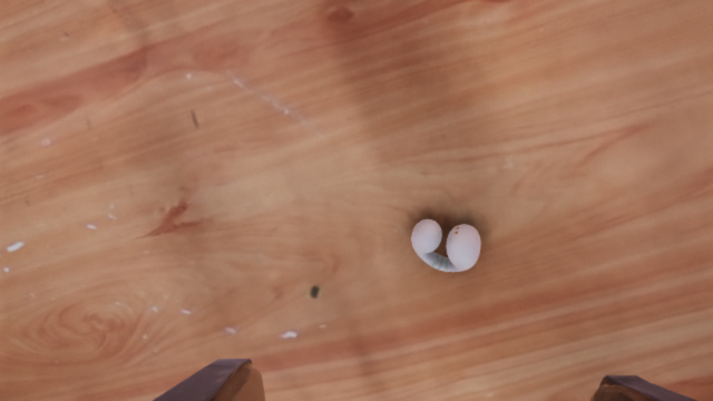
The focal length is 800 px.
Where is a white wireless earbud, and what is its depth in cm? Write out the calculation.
Location: (467, 247)
Endpoints: (412, 242), (479, 251)
Size in pixels = √((479 - 412)² + (251 - 242)²) = 68 px
Real size ≈ 2.6 cm
Depth = focal length · real size / size in pixels = 800 · 2.6 / 68 = 30.6 cm
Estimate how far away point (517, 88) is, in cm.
29.5
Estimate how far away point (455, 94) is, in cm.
29.9
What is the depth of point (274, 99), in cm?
30.8
